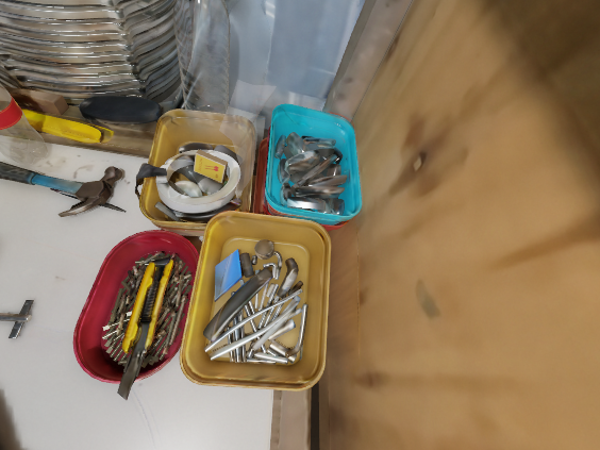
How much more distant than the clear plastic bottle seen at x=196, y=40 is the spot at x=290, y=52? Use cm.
about 10.3 cm
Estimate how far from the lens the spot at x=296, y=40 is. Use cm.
about 48.6 cm
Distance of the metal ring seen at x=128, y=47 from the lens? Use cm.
about 46.9 cm
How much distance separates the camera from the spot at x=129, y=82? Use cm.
about 52.4 cm
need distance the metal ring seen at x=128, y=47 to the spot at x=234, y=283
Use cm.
about 41.9 cm
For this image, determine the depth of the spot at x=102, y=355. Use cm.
about 39.1 cm
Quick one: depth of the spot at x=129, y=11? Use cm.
about 44.1 cm
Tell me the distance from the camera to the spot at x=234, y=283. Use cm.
about 39.4 cm
